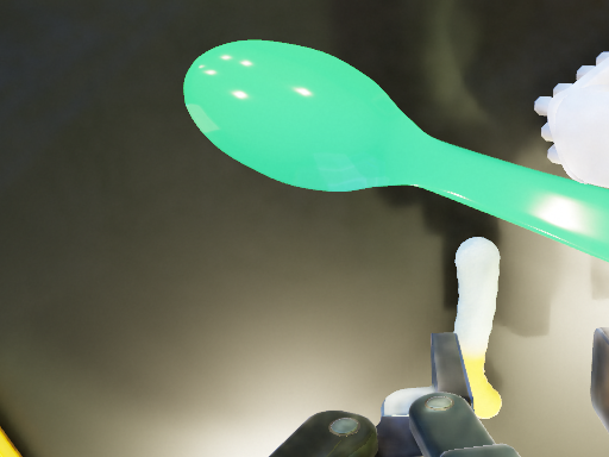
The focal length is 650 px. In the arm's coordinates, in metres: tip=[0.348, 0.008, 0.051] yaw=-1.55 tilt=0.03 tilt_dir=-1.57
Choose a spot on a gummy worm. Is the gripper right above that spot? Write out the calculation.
Gummy worm: pixel (481, 296)
Going straight down, the gripper lands at: (508, 330)
Gap right in the image: about -0.010 m
Gap up in the image: about 0.015 m
Image right, in the arm's axes = (cos(yaw), sin(yaw)) = (cos(-1.55), sin(-1.55)) = (0.021, -1.000)
Image up, in the arm's axes = (-sin(yaw), cos(yaw)) = (1.000, 0.021)
Move = gap right * image right + gap up * image up = -0.010 * (0.021, -1.000) + 0.015 * (1.000, 0.021) = (0.015, 0.010) m
New position = tip + move = (0.348, 0.008) + (0.015, 0.010) = (0.363, 0.018) m
Length of the move = sqrt(0.015^2 + 0.010^2) = 0.018 m
Lined up (within 0.02 m)? 0.018 < 0.02, so yes
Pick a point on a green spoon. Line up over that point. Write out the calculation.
Green spoon: pixel (270, 83)
Going straight down, the gripper lands at: (508, 330)
Gap right in the image: about -0.064 m
Gap up in the image: about 0.071 m
Image right, in the arm's axes = (cos(yaw), sin(yaw)) = (cos(-1.55), sin(-1.55)) = (0.021, -1.000)
Image up, in the arm's axes = (-sin(yaw), cos(yaw)) = (1.000, 0.021)
Move = gap right * image right + gap up * image up = -0.064 * (0.021, -1.000) + 0.071 * (1.000, 0.021) = (0.070, 0.065) m
New position = tip + move = (0.348, 0.008) + (0.070, 0.065) = (0.418, 0.073) m
Length of the move = sqrt(0.070^2 + 0.065^2) = 0.096 m
Lined up before moving (within 0.02 m)? 0.096 >= 0.02, so no
